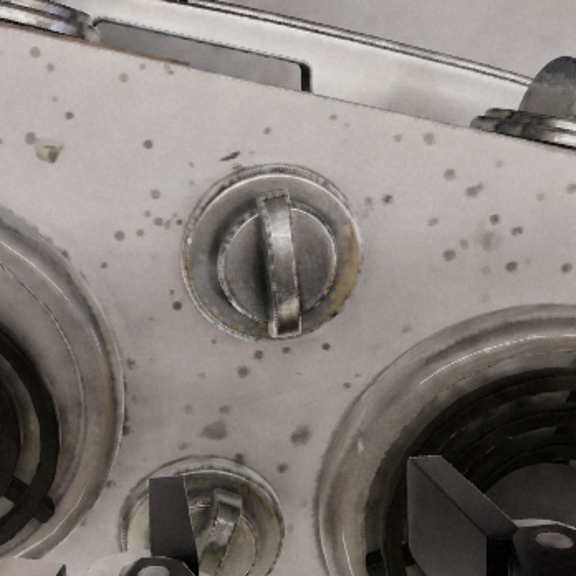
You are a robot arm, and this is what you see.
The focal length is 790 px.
1. To center the oven knob near 558,95 on the gripper's axis, what sideways and vertical motion is required (millimetres)? Reply in plain English.
To face the oven knob near 558,95 head-on, the hand should translate 113 millimetres to the right and 90 millimetres up.
2. Up or down, and how much, to bring the fingers in line with the stove knob near 278,259 in the wrist camera picture (millimetres)? Reply in plain English.
Viewed through the wrist-mounted camera, the stove knob near 278,259 is displaced vertically from the gripper's boresight by 42 millimetres up.
3. In this image, is the spot at 272,234 less than 31 millimetres from the tips of the fingers? Yes or no?
no
4. How deep is the oven knob near 558,95 relative to the fingertips, in the gripper's pointing direction (millimetres)? Reply in plain English.
The approach depth from the fingertips to the oven knob near 558,95 is about 119 millimetres.
5. Robot, is the spot at 538,394 under 50 millimetres from your finger tips? Yes or no?
no
6. Give the horizontal offset in the image from the fingertips to the spot at 512,416. Answer in millimetres. Reply in plain English.
Centering the tool tip on the spot at 512,416 calls for a sideways translation of 80 millimetres to the right.
